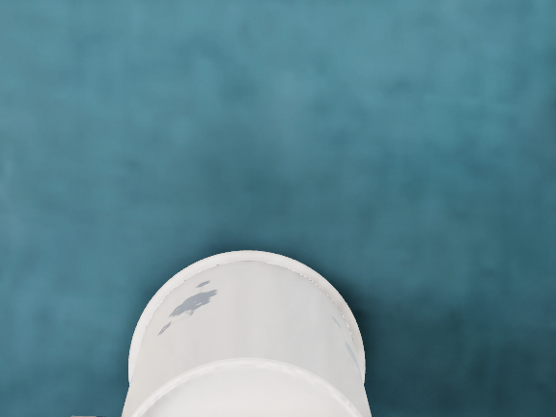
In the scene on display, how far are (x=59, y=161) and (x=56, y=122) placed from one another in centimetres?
1.2

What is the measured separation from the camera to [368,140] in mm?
211

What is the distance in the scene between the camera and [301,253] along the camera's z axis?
0.695 feet

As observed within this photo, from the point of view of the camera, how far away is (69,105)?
206 millimetres

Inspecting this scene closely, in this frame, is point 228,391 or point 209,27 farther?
point 209,27

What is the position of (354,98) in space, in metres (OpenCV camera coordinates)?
(0.024, -0.034, 0.210)

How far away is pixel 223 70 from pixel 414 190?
0.07m

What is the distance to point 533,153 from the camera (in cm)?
21.3

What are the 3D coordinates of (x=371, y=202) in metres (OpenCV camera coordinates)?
(0.029, -0.002, 0.212)

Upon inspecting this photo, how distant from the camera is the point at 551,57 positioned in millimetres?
212

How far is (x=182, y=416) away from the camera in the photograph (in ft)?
0.43

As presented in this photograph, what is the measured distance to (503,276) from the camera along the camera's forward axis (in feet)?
0.71

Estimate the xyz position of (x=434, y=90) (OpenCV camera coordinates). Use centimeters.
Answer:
(4.9, -3.7, 21.1)

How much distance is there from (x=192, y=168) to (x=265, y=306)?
0.06m

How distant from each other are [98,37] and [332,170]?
0.08 m

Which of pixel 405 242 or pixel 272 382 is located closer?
pixel 272 382

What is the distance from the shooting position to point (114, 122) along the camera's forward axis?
0.679 feet

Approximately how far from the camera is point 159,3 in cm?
20.5

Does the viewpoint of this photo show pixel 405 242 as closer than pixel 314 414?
No

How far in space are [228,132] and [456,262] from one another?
0.08 m

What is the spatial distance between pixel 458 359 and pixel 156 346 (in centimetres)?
10.4
